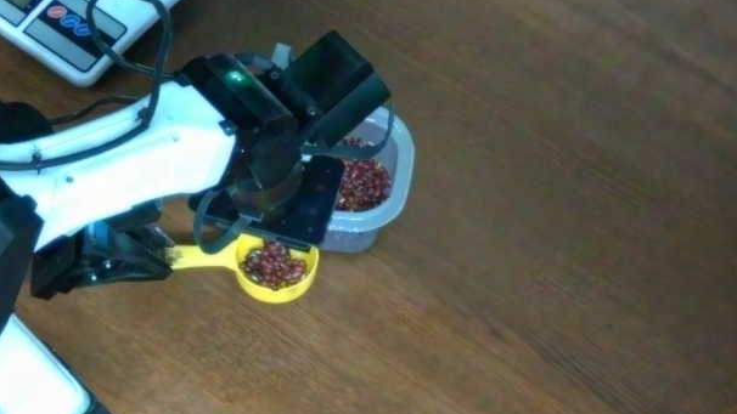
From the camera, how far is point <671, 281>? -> Roughly 2.59 metres.
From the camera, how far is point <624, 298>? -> Roughly 2.57 metres.
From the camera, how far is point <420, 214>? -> Roughly 2.61 metres.
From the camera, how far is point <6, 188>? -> Roughly 2.04 metres.
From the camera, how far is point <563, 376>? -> Roughly 2.53 metres.
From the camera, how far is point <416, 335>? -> Roughly 2.54 metres.
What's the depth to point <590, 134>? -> Roughly 2.66 metres.
